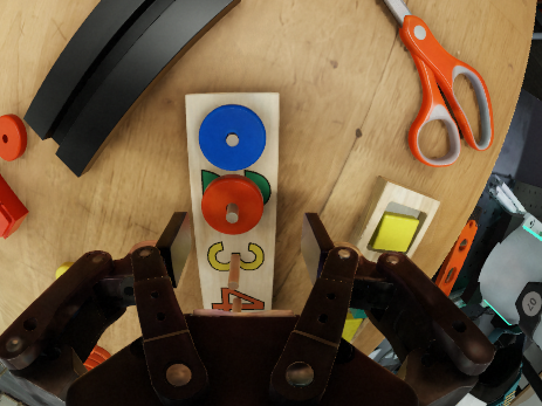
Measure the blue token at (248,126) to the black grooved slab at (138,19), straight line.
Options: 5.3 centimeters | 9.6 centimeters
9.6 centimeters

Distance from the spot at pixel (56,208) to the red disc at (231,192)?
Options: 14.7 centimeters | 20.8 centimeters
14.7 centimeters

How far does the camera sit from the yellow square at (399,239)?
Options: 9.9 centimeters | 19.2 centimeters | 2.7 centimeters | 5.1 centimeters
19.2 centimeters

